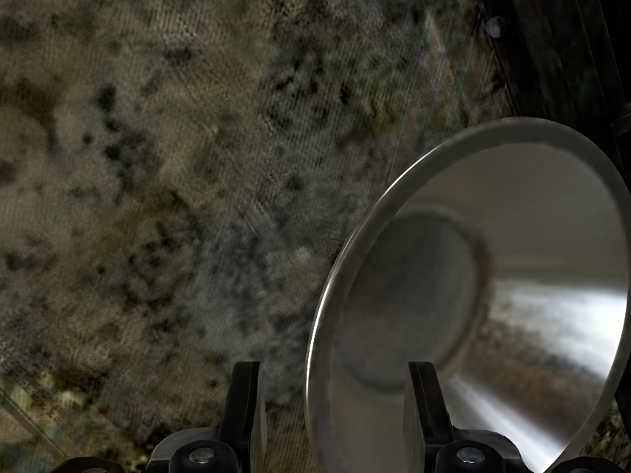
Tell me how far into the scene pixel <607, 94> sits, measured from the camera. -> It's 265 mm away.
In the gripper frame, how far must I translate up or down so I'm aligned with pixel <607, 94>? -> Looks like 61 mm up.
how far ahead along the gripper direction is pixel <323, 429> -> It's 19 mm.
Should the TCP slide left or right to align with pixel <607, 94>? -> My answer: right.
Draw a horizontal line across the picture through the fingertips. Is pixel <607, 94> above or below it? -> In the picture, pixel <607, 94> is above the fingertips.
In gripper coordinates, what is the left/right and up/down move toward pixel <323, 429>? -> You'd move 2 mm left and 21 mm down.
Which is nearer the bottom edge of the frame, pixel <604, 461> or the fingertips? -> Pixel <604, 461> is closer to the bottom edge than the fingertips.
